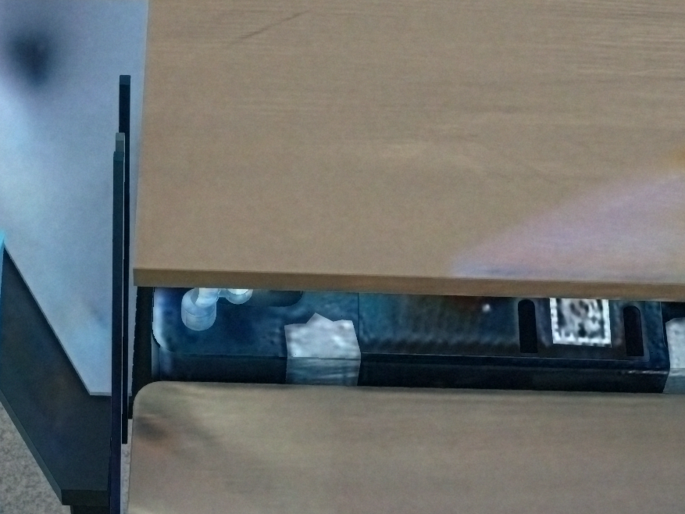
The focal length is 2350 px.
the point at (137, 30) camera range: 1.45 m
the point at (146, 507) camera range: 1.24 m
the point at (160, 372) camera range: 1.29 m
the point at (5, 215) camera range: 1.37 m
